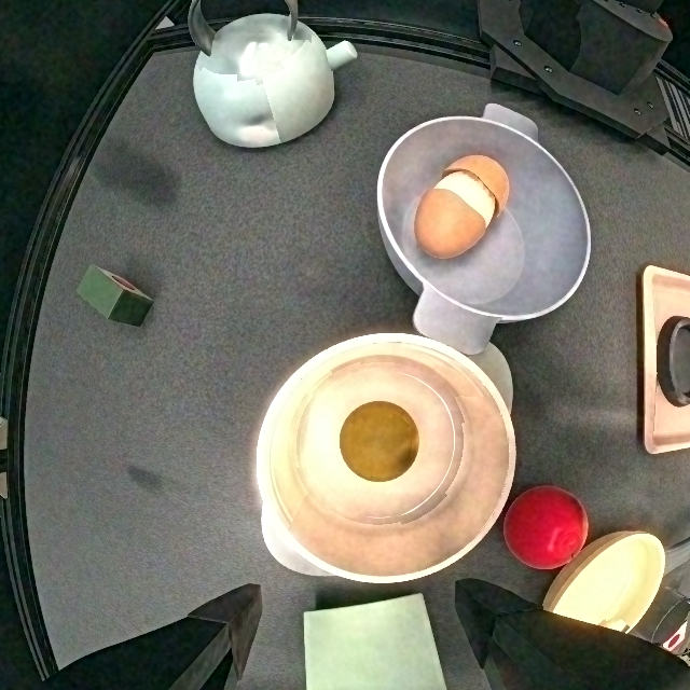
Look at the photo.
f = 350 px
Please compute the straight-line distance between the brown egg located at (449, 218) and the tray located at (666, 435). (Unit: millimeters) 242
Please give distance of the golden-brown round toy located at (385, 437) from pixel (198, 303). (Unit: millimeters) 141
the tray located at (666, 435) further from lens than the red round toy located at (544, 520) Yes.
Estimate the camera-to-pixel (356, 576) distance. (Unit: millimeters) 139
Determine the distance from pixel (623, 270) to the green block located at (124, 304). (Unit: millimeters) 347
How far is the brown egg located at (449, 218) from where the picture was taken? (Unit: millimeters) 169
